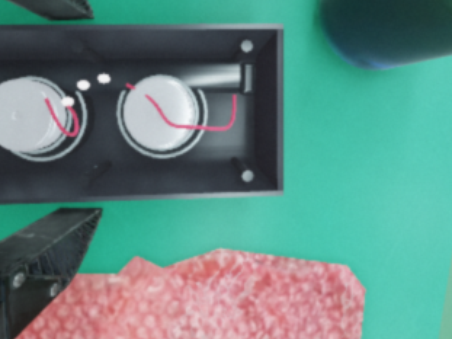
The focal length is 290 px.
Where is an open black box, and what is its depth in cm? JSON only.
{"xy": [218, 105], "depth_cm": 21.2}
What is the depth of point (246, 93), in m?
0.208
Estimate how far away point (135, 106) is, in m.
0.170
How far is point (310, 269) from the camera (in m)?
0.222
